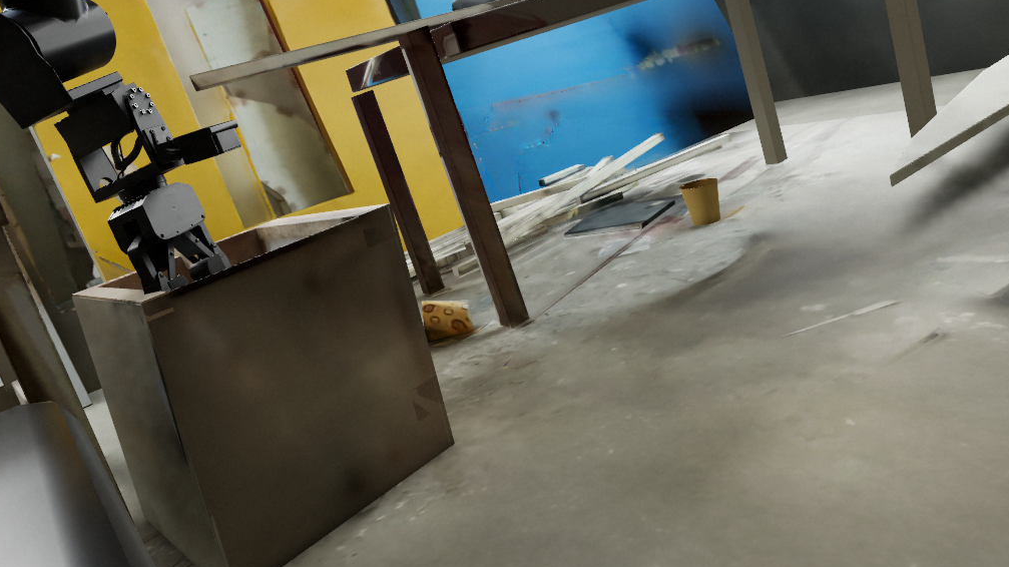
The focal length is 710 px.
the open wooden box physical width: 0.41 m.
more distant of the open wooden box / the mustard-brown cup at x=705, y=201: The mustard-brown cup.
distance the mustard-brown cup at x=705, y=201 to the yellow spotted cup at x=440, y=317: 0.66 m.
